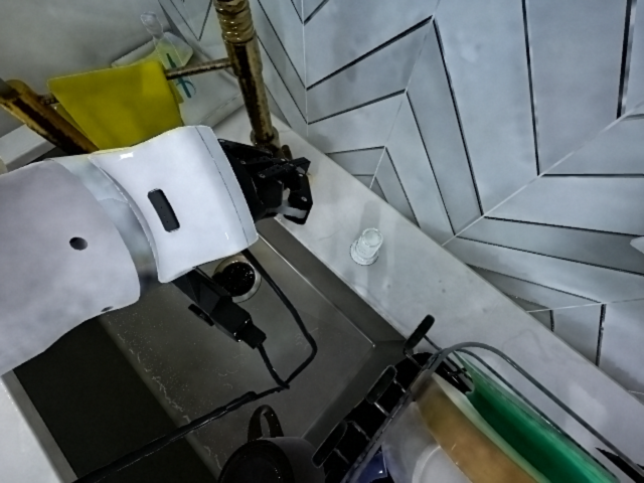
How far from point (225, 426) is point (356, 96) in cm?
63.5

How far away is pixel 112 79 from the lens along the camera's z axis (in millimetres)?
231

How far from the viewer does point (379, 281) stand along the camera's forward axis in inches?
15.14

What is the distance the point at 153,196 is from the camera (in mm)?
122

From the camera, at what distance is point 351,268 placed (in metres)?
0.391

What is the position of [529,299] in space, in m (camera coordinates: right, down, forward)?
(0.287, 0.080, 0.349)

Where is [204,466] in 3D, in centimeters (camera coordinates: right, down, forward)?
(-22.1, 42.4, 47.7)

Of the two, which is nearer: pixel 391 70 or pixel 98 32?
pixel 391 70

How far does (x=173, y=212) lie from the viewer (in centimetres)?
12.5

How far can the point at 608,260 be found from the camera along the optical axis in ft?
0.779

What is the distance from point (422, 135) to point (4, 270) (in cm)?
32.7

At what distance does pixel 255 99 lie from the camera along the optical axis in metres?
0.289

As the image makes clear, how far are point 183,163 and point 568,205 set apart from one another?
307mm

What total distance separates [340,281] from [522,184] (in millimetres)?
264

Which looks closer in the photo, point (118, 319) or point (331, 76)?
point (331, 76)

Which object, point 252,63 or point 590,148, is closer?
point 590,148

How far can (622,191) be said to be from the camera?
0.194 m
